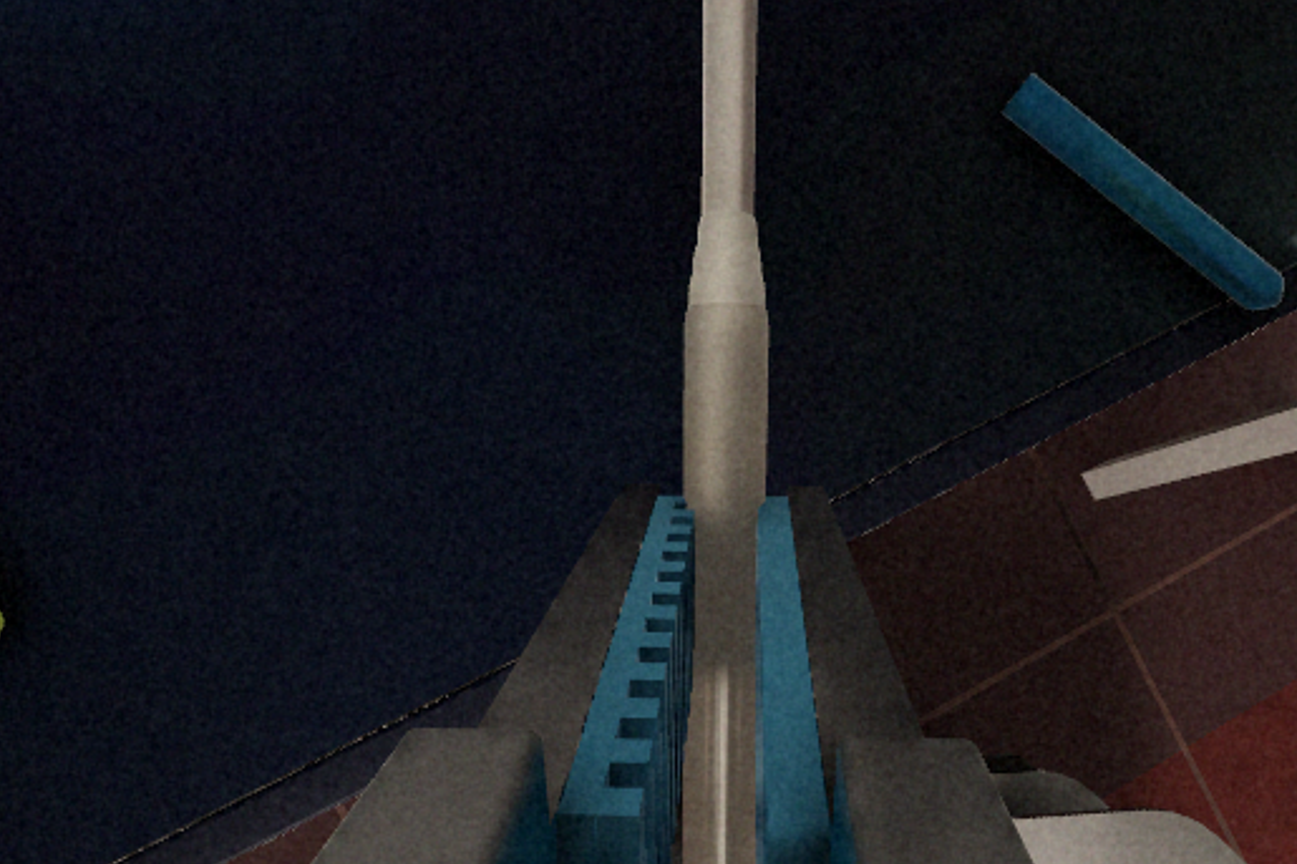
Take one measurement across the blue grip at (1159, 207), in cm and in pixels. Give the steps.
True span ≈ 9.3 cm
Edge pixels: (1017, 93), (1278, 303)
Apparent span = sqrt((1278 - 1017)^2 + (303 - 93)^2) = 335 px
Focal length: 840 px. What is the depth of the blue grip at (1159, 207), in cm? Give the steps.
Depth = focal length * true span / apparent span = 840 * 9.3 / 335 = 23.3 cm
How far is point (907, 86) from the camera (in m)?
0.236
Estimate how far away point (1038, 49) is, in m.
0.243
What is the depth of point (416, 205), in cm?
21.2
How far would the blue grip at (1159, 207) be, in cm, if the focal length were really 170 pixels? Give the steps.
Depth = focal length * true span / apparent span = 170 * 9.3 / 335 = 4.7 cm
